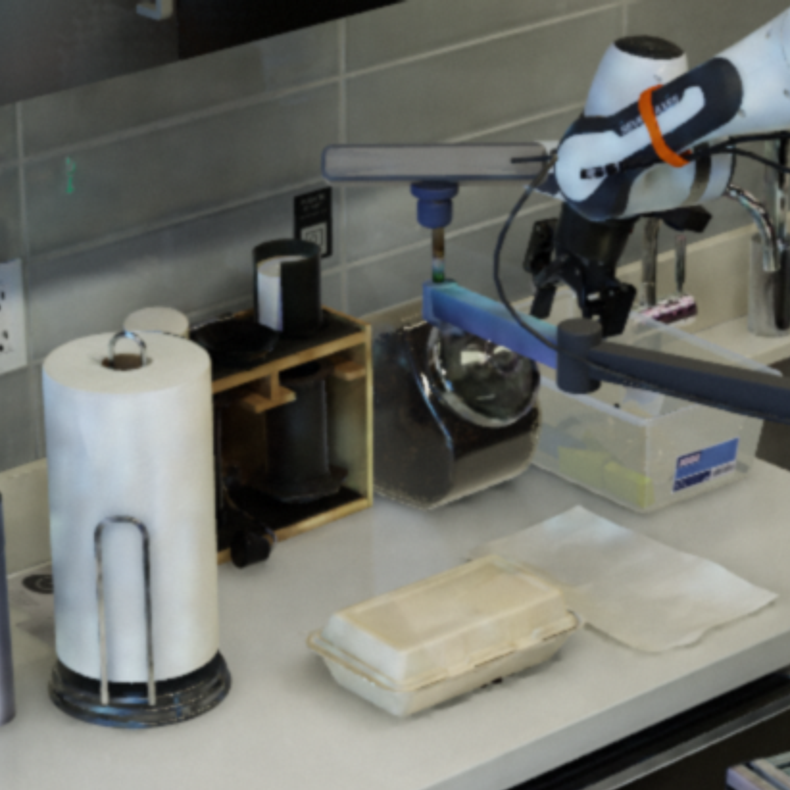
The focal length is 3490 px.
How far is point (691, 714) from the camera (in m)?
3.24
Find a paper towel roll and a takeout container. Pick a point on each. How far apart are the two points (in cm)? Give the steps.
Paper towel roll: pixel (164, 444), depth: about 303.1 cm
Takeout container: pixel (481, 596), depth: about 319.4 cm
Difference in the image plane: about 31.7 cm
Depth difference = 319.4 - 303.1 = 16.3 cm
Distance = sqrt(difference in the image plane^2 + depth difference^2) = sqrt(31.7^2 + 16.3^2) = 35.6 cm
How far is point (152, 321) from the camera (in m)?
3.38
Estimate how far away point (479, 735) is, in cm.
309.8
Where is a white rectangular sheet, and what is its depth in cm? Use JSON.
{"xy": [631, 566], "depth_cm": 340.4}
